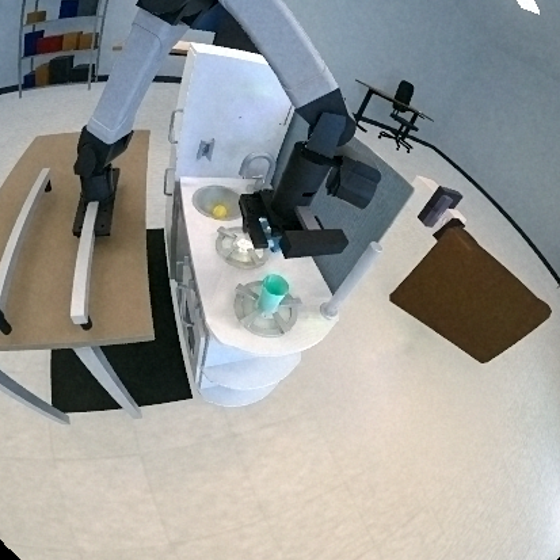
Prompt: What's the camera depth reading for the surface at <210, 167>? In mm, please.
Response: ~761 millimeters

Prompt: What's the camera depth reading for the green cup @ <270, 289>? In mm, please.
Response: ~534 millimeters

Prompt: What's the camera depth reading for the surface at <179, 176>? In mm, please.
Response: ~746 millimeters

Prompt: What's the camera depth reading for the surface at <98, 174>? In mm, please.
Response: ~365 millimeters

